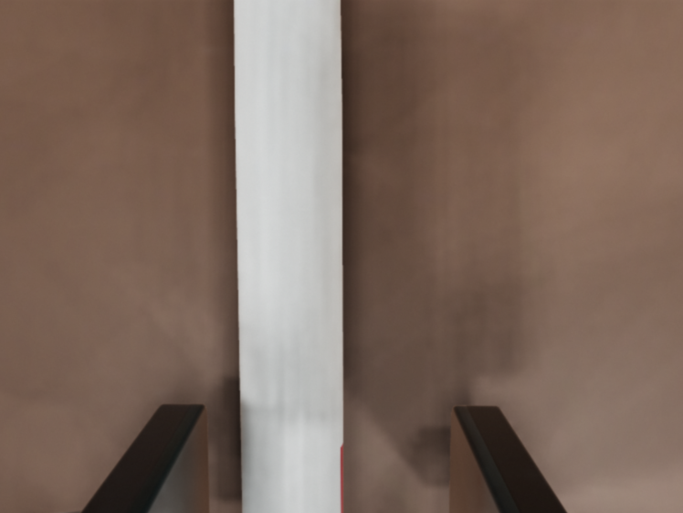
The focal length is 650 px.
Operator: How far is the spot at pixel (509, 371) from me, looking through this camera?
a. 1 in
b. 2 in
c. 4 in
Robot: c
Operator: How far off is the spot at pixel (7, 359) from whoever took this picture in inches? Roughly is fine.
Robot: 4 in
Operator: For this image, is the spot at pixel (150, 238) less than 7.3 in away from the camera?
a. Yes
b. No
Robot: a
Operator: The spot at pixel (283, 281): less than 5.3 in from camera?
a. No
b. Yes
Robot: b
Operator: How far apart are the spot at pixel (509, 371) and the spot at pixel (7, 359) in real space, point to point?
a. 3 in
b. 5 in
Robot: a
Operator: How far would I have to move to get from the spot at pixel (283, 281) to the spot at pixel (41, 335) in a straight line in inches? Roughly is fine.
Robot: 2 in
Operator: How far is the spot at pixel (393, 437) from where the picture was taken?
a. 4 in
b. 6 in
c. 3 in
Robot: a
